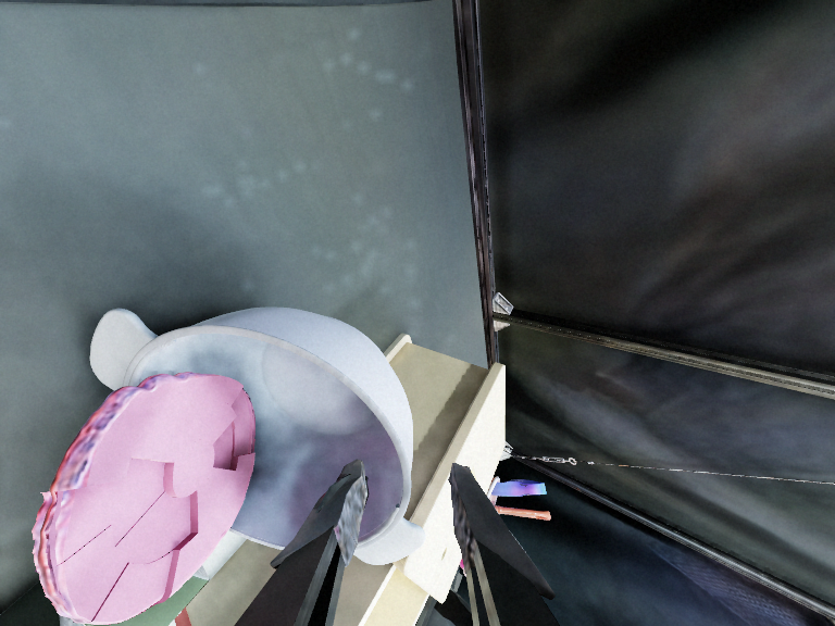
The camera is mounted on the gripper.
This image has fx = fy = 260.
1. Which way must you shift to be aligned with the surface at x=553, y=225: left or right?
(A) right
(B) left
(A) right
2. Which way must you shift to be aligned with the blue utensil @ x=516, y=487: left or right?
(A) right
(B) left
(A) right
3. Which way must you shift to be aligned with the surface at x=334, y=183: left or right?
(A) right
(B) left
(B) left
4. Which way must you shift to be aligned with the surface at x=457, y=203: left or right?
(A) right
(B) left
(A) right
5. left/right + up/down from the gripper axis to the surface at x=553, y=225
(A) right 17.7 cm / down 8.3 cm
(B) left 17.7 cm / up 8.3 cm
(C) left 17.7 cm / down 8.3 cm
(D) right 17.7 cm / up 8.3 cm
(D) right 17.7 cm / up 8.3 cm
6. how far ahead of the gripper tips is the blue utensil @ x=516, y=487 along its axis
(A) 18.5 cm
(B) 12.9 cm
(B) 12.9 cm
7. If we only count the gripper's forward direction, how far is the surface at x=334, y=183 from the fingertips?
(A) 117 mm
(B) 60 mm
(A) 117 mm
